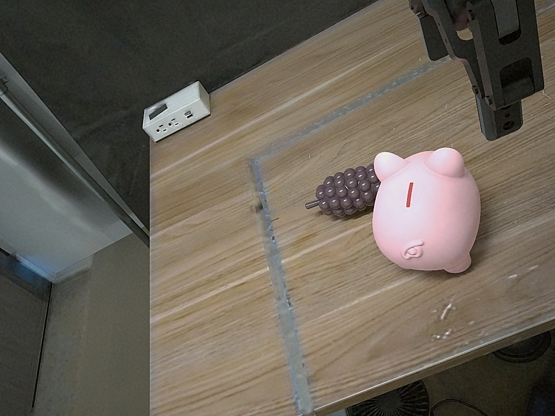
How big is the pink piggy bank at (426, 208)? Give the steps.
True span ≈ 13.8 cm
Endpoints: (425, 270), (428, 151)
Apparent span = sqrt((428 - 425)^2 + (270 - 151)^2) = 119 px
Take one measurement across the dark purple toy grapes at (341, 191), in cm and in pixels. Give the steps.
True span ≈ 6.0 cm
Endpoints: (335, 173), (350, 214)
Apparent span = sqrt((350 - 335)^2 + (214 - 173)^2) = 44 px
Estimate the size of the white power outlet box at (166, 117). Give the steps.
True span ≈ 15.4 cm
Endpoints: (144, 130), (209, 95)
Apparent span = sqrt((209 - 144)^2 + (130 - 95)^2) = 74 px
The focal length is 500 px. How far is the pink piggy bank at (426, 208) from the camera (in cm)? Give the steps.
Distance = focal length * true span / apparent span = 500 * 13.8 / 119 = 58.0 cm
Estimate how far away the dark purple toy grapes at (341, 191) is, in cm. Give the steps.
Distance = focal length * true span / apparent span = 500 * 6.0 / 44 = 68.2 cm
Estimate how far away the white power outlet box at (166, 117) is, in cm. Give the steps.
Distance = focal length * true span / apparent span = 500 * 15.4 / 74 = 104.1 cm
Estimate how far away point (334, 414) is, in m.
1.416
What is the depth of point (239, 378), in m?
0.644
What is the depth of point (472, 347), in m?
0.539
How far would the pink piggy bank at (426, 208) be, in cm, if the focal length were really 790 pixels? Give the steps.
Distance = focal length * true span / apparent span = 790 * 13.8 / 119 = 91.6 cm
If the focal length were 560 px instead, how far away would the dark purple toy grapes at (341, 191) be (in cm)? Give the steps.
Distance = focal length * true span / apparent span = 560 * 6.0 / 44 = 76.4 cm
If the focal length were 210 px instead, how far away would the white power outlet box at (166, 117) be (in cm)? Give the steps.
Distance = focal length * true span / apparent span = 210 * 15.4 / 74 = 43.7 cm
